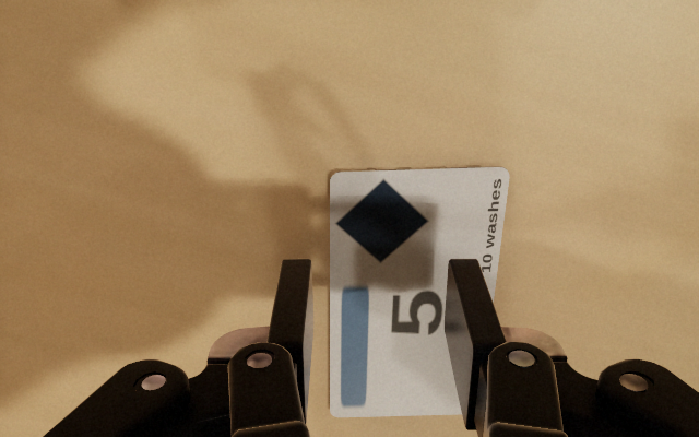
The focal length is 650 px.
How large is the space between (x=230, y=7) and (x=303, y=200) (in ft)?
0.177

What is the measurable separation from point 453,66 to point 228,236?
78 mm

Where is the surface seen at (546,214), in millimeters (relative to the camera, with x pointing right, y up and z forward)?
(56, 1, 185)

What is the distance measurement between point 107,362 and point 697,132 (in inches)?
7.25

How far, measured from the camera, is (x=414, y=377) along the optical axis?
0.206m

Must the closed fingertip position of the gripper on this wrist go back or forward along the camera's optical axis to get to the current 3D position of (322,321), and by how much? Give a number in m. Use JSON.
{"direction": "forward", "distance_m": 0.033}

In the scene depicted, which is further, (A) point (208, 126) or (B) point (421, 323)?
(B) point (421, 323)

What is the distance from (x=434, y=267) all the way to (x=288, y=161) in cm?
5.2

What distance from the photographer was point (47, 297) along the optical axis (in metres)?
0.194

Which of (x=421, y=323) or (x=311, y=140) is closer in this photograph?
(x=311, y=140)

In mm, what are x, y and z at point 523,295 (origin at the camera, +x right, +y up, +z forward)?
(52, -23, 196)

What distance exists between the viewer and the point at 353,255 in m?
0.187

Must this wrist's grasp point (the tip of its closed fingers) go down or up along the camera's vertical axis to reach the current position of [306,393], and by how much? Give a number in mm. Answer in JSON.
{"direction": "down", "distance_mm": 19}

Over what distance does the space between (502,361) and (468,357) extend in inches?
0.61

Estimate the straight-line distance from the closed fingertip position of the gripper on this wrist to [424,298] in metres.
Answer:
0.032

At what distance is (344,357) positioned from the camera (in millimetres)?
202

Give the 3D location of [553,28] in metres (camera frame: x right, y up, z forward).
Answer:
(0.051, 0.047, 0.163)

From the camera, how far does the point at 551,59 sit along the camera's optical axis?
167 mm

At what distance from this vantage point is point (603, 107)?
6.78 inches

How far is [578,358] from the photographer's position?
207mm

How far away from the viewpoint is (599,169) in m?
0.180

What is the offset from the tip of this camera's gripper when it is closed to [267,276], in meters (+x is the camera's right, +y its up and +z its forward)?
(-0.032, 0.001, 0.026)

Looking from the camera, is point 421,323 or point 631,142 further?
point 421,323

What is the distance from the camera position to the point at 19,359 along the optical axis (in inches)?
7.99

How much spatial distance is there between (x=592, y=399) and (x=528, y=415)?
19 millimetres
